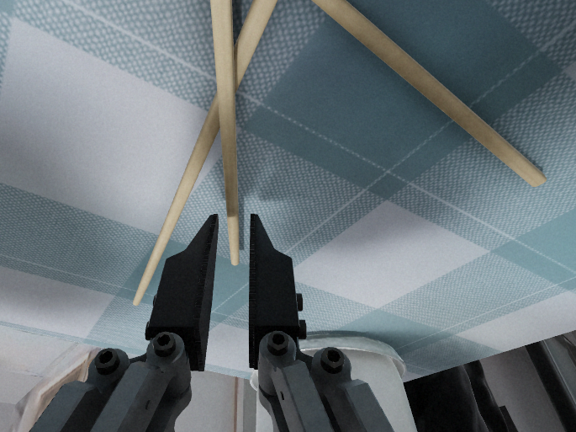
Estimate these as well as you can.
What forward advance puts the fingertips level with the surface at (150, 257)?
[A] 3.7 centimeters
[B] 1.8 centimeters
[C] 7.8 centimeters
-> B
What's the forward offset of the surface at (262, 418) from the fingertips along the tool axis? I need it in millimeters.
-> 10 millimeters.
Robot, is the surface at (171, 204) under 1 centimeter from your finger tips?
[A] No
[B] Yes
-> A
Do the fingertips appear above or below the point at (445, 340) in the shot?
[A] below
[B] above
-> B
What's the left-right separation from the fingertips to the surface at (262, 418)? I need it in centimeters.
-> Right: 1.4 centimeters.
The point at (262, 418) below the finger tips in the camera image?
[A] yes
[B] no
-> A
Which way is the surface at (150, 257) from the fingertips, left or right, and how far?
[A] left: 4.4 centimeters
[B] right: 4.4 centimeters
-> A
